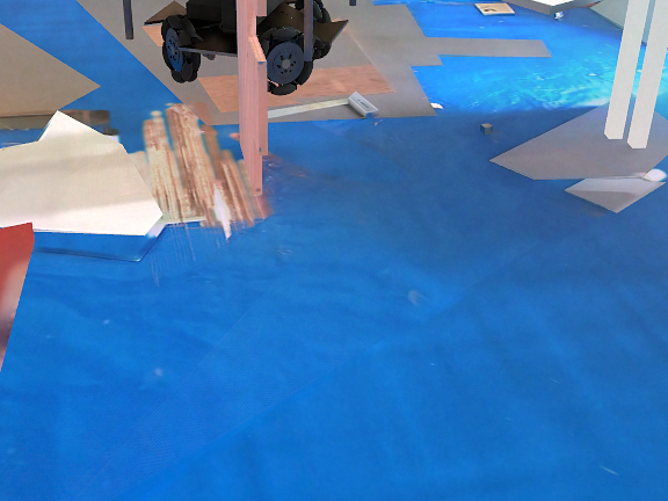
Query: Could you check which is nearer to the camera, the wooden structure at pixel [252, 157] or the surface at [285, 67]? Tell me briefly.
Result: That's the wooden structure at pixel [252, 157].
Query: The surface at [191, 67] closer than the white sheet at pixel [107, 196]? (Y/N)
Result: N
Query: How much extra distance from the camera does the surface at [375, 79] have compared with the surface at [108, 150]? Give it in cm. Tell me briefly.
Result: Estimated 54 cm.
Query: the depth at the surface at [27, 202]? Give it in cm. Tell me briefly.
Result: I'd say 195 cm.
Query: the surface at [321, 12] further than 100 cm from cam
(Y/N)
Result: Y
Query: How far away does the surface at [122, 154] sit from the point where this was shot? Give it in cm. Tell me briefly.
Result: Approximately 211 cm.
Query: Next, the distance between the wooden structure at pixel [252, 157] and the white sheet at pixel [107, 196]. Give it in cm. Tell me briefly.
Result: About 31 cm apart.
